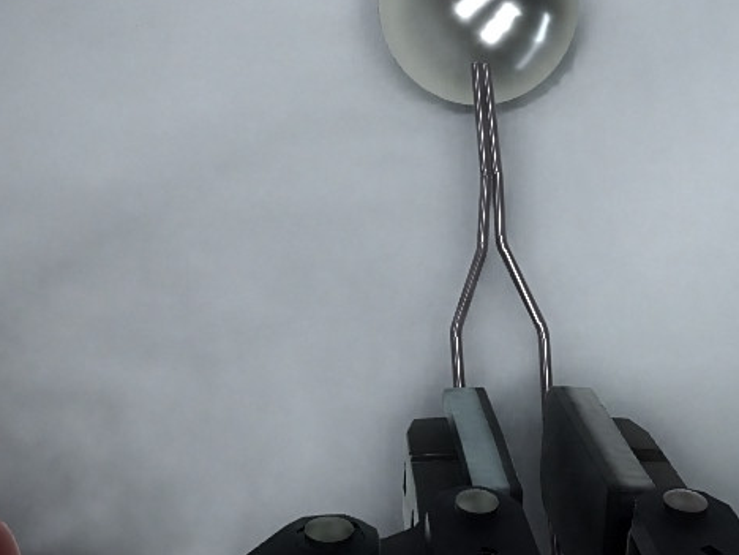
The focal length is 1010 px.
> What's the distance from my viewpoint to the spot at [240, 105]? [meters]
Estimated at 0.190 meters.
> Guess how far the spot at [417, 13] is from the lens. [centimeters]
Close to 19.1 centimeters.
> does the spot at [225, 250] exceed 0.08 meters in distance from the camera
yes
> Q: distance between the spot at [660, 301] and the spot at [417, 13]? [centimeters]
Around 7.0 centimeters, point to point.
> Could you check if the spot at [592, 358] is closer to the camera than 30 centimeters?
yes
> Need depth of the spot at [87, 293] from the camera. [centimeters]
Depth: 17.8 centimeters.
